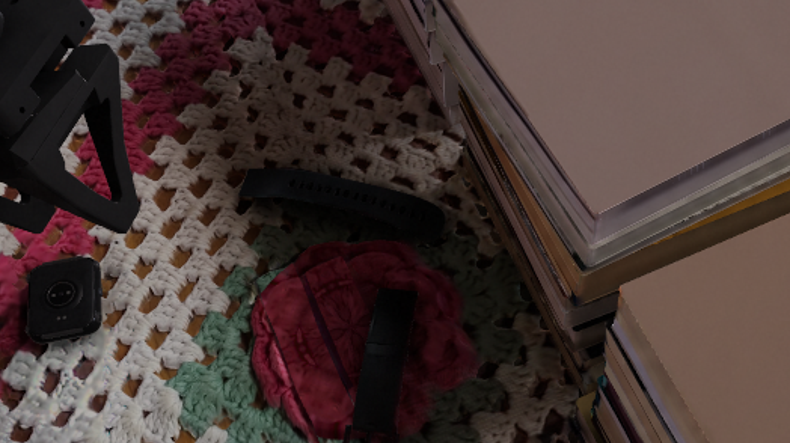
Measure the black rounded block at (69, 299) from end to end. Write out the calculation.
Actual size ≈ 3.6 cm
Endpoints: (28, 299), (100, 299)
Size in pixels = 100 − 28 = 72 px
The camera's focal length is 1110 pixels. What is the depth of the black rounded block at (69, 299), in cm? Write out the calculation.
Distance = focal length × actual size / size in pixels = 1110 × 3.6 / 72 = 55.5 cm
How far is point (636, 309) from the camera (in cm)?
39.1
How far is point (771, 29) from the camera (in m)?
0.467
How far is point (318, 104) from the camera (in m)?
0.657
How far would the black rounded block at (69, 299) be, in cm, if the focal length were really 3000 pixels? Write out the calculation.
Distance = focal length × actual size / size in pixels = 3000 × 3.6 / 72 = 150.0 cm
